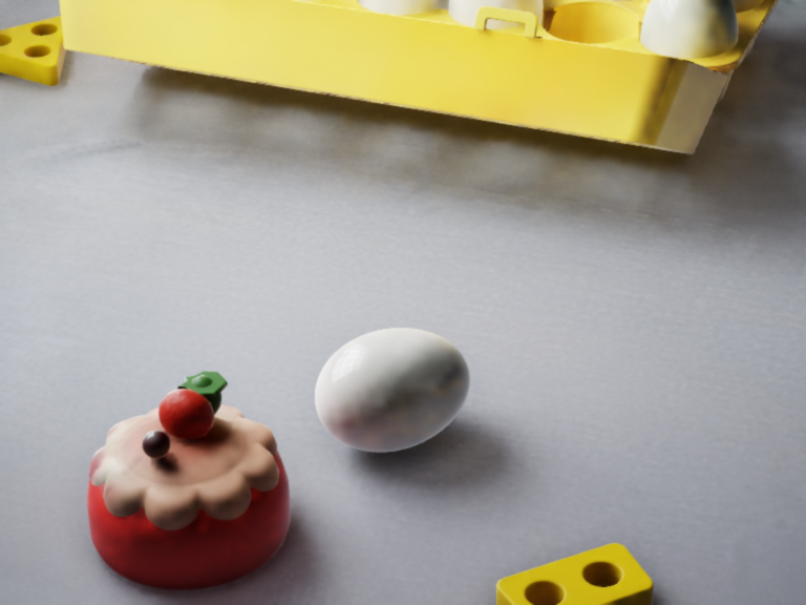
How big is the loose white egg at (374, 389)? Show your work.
True size: about 5.2 cm
Edge pixels: (314, 389), (469, 389)
Apparent size = 469 - 314 = 155 px
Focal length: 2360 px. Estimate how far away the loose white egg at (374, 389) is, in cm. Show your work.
Depth = focal length * true size / apparent size = 2360 * 5.2 / 155 = 79.2 cm
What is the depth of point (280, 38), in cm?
93.4
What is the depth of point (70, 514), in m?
0.77
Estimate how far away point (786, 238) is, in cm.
90.9
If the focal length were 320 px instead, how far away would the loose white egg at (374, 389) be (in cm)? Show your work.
Depth = focal length * true size / apparent size = 320 * 5.2 / 155 = 10.7 cm
